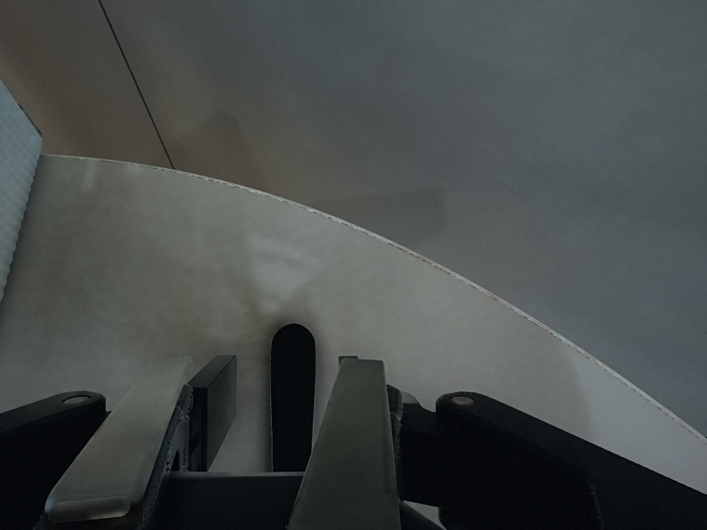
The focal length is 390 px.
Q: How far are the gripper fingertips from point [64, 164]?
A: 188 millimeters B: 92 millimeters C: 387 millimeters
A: A
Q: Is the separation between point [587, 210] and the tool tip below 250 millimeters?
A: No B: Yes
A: A
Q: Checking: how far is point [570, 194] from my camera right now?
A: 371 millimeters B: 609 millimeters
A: A
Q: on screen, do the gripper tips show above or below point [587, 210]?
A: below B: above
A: A
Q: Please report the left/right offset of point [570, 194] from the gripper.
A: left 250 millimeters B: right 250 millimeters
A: B
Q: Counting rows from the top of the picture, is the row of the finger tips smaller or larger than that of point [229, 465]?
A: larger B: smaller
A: B
